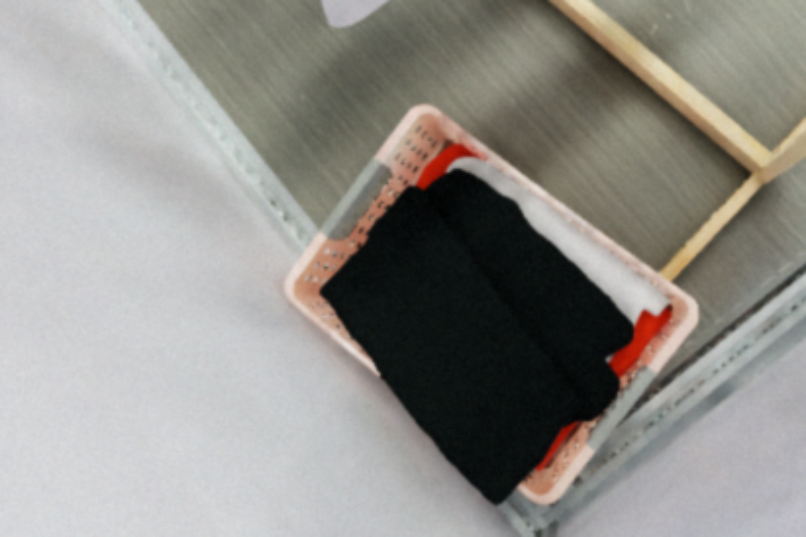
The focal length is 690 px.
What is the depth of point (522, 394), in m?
0.562
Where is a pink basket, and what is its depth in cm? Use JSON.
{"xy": [430, 116], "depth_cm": 58.9}
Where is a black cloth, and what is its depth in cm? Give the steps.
Location: (453, 283)
Endpoints: (375, 221), (572, 422)
Apparent span = √((572 - 375)² + (422 - 221)²) = 281 px
True span ≈ 24.0 cm
Distance from the camera = focal length · true span / apparent span = 690 · 24.0 / 281 = 58.9 cm
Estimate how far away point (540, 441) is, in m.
0.560
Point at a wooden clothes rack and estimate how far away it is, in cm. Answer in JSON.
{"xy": [599, 26], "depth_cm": 61.0}
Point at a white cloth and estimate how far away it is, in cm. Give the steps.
Location: (610, 279)
Endpoints: (461, 158), (656, 315)
Apparent span = √((656 - 461)² + (315 - 158)²) = 250 px
True span ≈ 21.6 cm
Distance from the camera = focal length · true span / apparent span = 690 · 21.6 / 250 = 59.6 cm
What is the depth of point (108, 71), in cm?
63.3
